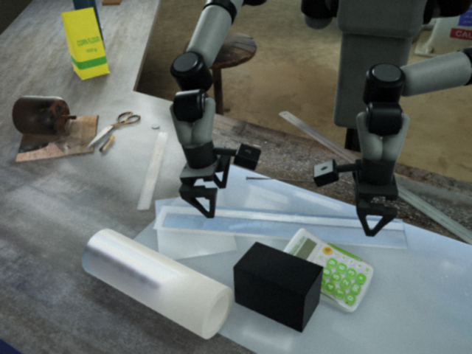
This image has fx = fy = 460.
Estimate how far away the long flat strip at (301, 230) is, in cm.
89.3
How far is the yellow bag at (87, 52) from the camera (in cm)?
137.3
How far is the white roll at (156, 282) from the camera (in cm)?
77.7
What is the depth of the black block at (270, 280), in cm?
76.2
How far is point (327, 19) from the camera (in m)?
1.19
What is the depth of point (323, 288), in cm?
77.2
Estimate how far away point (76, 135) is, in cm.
121.4
